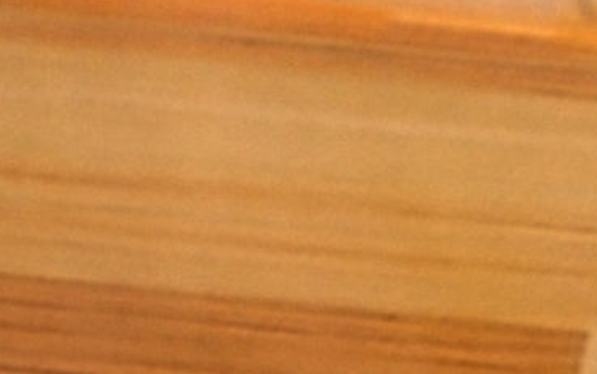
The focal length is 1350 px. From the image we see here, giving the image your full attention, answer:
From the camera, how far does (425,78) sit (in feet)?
0.551

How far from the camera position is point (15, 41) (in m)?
0.164

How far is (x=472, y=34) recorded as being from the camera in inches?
6.55

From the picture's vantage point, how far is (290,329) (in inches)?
7.01

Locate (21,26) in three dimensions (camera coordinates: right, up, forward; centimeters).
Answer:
(-3.4, 1.9, 16.4)

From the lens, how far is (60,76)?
0.166 m

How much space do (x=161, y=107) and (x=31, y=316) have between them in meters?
0.033

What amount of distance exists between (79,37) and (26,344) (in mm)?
42

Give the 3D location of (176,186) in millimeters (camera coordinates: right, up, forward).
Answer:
(-16, 0, 171)

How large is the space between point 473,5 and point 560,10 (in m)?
0.011

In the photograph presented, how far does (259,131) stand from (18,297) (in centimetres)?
3.9

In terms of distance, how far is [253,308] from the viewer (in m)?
0.177

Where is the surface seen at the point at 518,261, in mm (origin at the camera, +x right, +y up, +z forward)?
(29, -10, 176)

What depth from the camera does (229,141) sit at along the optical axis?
0.169 meters

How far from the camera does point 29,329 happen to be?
0.579 ft

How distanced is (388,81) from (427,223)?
19 mm

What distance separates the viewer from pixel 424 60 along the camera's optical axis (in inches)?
6.58
